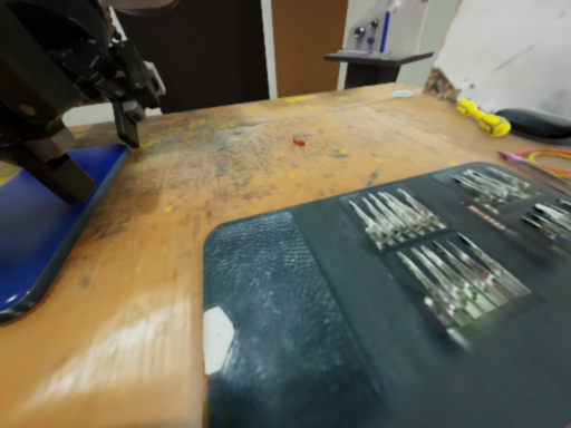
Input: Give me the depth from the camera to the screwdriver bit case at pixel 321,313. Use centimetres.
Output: 7.4
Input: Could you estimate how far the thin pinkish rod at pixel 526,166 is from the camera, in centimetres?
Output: 13.9
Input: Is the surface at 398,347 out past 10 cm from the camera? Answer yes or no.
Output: no
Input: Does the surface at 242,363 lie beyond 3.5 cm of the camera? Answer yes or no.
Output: yes
